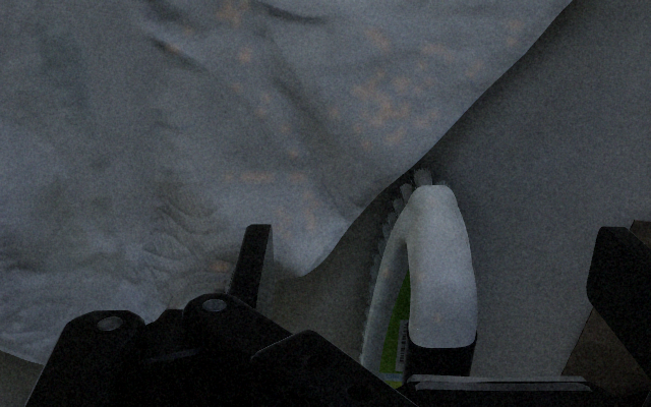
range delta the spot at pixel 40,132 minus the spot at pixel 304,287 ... -3.4cm.
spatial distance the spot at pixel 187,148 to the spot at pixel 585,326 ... 17.5cm.
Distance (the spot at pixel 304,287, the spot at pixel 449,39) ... 11.4cm.
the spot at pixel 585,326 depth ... 24.7cm.
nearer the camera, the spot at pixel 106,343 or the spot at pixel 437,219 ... The spot at pixel 106,343.
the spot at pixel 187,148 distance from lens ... 20.1cm.
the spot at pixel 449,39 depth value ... 17.2cm.
